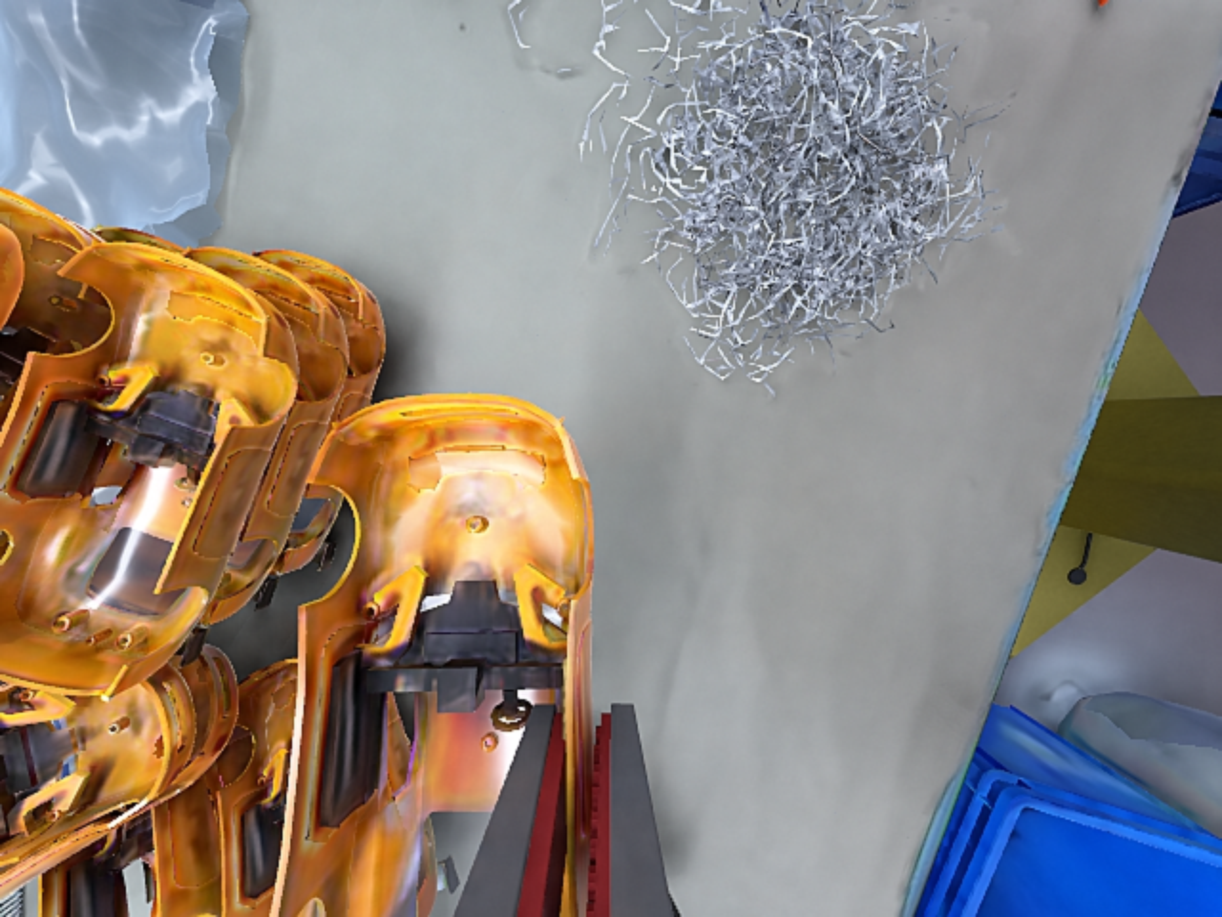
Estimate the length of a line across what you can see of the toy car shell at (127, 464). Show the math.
Real size: about 13.5 cm
Edges: (45, 691), (202, 263)
Size in the image = sqrt((202 - 45)^2 + (691 - 263)^2) = 456 px
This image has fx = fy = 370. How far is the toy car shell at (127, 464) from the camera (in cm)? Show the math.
Depth = focal length * real size / size in the image = 370 * 13.5 / 456 = 11.0 cm
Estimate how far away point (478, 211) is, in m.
0.169
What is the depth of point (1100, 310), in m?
0.173
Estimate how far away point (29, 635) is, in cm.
11.5
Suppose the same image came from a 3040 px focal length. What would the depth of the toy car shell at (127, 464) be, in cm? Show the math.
Depth = focal length * real size / size in the image = 3040 * 13.5 / 456 = 90.0 cm
